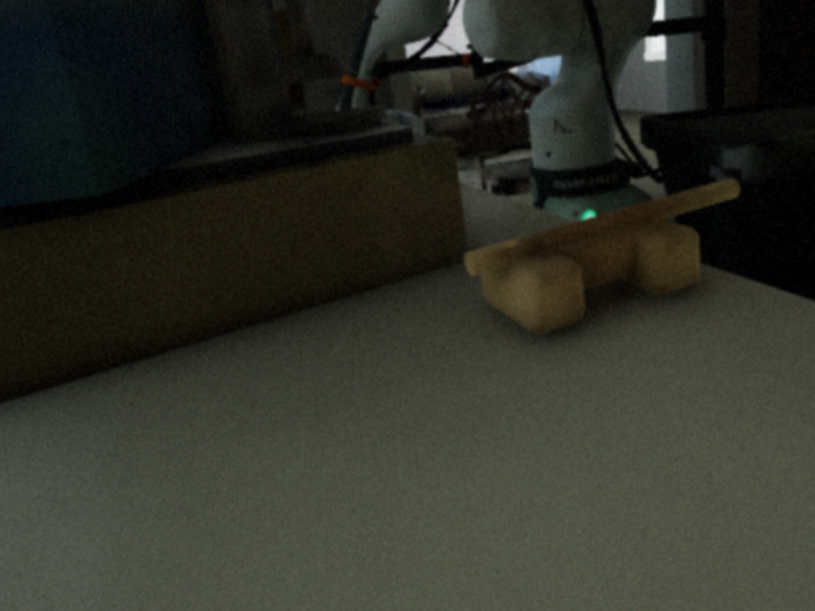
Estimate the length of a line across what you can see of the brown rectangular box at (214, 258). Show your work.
Physical size ≈ 5.7 cm
Opposite edges: (198, 182), (230, 332)
Size in pixels = √((230 − 198)² + (332 − 182)²) = 153 px
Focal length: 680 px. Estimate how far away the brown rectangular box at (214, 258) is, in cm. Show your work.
Depth = focal length × physical size / size in pixels = 680 × 5.7 / 153 = 25.3 cm
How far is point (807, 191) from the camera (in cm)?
79.9
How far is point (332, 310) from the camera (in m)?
0.265
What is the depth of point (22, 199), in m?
0.203
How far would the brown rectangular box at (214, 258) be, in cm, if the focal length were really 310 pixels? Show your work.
Depth = focal length × physical size / size in pixels = 310 × 5.7 / 153 = 11.5 cm
